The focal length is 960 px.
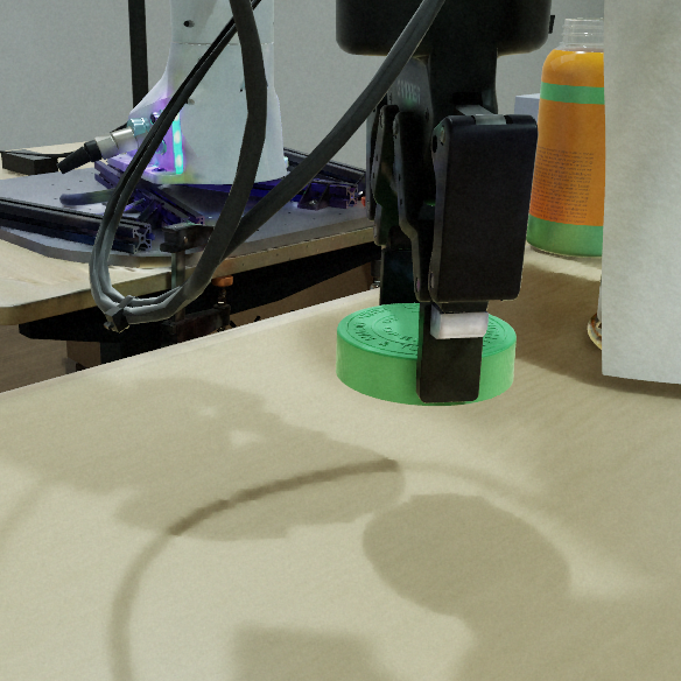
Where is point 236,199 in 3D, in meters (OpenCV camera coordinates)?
(-0.025, -0.034, 0.228)

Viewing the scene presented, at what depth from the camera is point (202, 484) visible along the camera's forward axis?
0.412 m

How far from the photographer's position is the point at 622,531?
38.9cm

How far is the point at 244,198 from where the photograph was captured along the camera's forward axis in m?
0.228

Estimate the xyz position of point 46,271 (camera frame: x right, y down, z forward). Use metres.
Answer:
(-0.274, -0.065, 0.870)

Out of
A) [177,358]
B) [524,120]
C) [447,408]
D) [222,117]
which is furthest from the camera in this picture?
[222,117]

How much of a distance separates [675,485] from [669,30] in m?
0.230

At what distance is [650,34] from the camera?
0.504 meters

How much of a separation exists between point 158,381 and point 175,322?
37.1 centimetres

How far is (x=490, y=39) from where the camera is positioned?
0.312m

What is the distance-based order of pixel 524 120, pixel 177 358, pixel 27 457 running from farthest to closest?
pixel 177 358, pixel 27 457, pixel 524 120

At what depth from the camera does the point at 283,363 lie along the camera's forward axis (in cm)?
55.0

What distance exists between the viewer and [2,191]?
115.2 centimetres

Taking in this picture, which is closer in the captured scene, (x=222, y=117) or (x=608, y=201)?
(x=608, y=201)

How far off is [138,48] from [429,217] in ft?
4.474

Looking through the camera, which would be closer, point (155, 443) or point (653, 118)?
point (155, 443)

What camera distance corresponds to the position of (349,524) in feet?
1.266

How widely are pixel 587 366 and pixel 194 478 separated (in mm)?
253

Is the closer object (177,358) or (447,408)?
(447,408)

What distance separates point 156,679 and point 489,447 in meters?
0.213

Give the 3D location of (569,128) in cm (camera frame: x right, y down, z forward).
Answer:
(17.4, -16.2, 75.2)

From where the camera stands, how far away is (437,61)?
1.024 feet

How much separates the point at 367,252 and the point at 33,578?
800 millimetres
